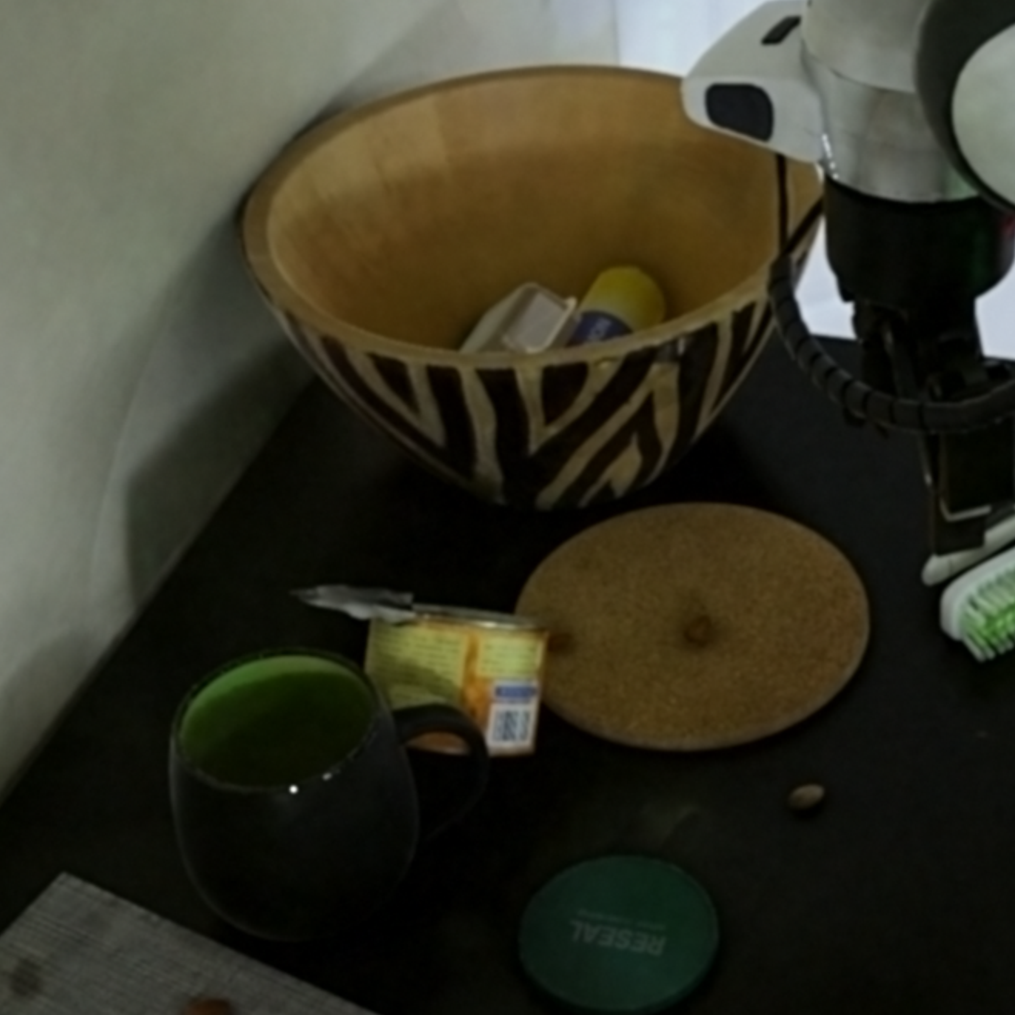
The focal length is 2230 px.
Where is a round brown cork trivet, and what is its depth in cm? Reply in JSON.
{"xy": [807, 609], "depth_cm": 114.2}
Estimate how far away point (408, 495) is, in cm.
124.9
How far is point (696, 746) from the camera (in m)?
1.074
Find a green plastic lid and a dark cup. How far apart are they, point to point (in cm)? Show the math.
Green plastic lid: at (592, 966), depth ≈ 96.4 cm
Dark cup: at (247, 803), depth ≈ 91.9 cm
Gap in the image plane ≈ 16.1 cm
Depth gap = 96.4 - 91.9 = 4.5 cm
Total distance = √(gap in the image plane² + depth gap²) = √(16.1² + 4.5²) = 16.7 cm
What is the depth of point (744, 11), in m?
1.820
